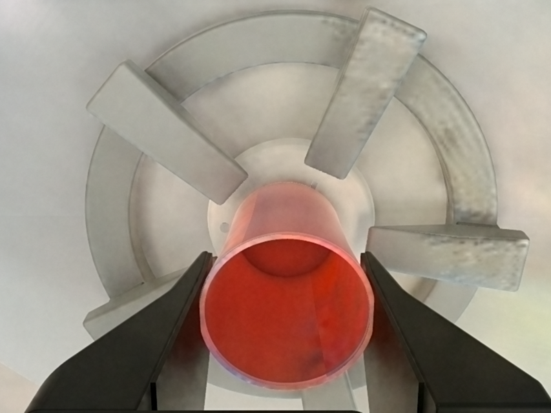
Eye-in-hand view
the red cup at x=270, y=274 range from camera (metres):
0.226
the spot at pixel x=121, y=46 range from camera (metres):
0.219
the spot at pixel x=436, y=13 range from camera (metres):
0.214
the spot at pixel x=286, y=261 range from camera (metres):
0.225
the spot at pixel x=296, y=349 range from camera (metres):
0.193
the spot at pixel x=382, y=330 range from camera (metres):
0.162
